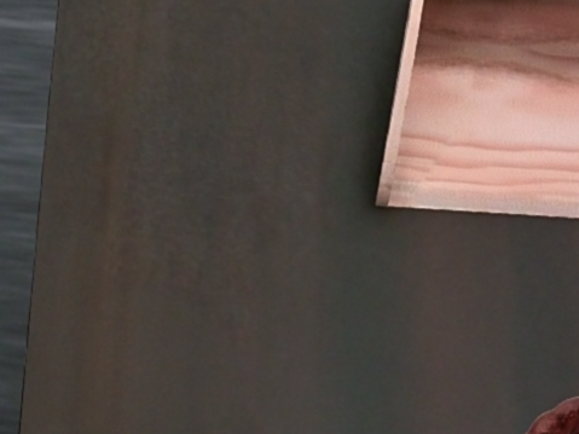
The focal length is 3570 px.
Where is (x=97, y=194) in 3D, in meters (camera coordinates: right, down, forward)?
(-0.094, -0.011, 1.740)

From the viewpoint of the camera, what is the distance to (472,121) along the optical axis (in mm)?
1793

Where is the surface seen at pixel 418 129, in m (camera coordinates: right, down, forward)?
(0.065, -0.043, 1.785)

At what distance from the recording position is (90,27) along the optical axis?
182.4 cm

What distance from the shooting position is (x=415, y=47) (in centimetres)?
176.3

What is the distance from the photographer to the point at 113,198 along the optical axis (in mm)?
1738

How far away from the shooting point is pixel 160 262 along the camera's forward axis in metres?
1.711

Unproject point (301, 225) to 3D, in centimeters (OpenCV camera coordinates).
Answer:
(0.6, 0.4, 173.8)

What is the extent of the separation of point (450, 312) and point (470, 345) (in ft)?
0.073

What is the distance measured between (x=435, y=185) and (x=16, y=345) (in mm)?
930

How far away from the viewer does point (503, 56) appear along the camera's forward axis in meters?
1.830

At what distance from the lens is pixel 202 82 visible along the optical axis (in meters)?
1.802

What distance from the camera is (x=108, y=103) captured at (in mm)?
1786

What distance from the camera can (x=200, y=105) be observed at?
70.49 inches
